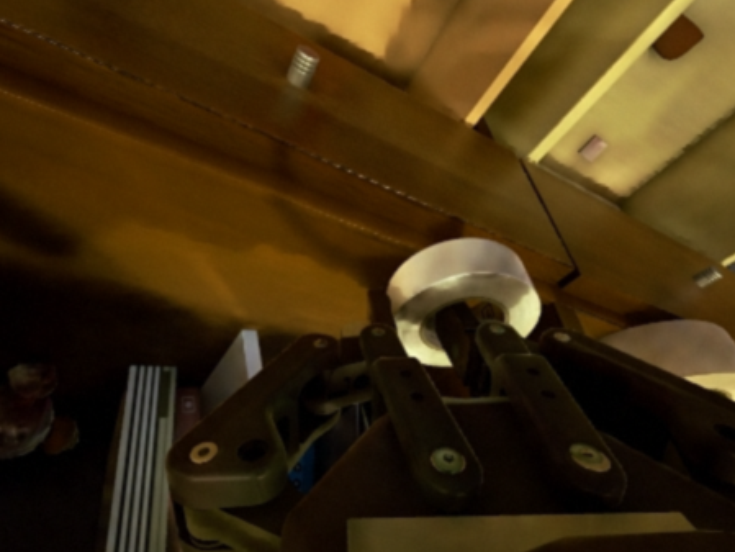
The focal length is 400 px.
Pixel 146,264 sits 0.190 m from the camera.
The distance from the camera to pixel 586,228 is 0.283 m.
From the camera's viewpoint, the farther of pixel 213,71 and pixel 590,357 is pixel 213,71.
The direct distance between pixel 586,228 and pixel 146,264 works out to 0.277 m.
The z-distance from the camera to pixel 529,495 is 0.071 m.
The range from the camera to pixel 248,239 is 0.181 m.
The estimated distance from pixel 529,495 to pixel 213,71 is 0.184 m.
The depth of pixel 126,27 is 0.156 m.
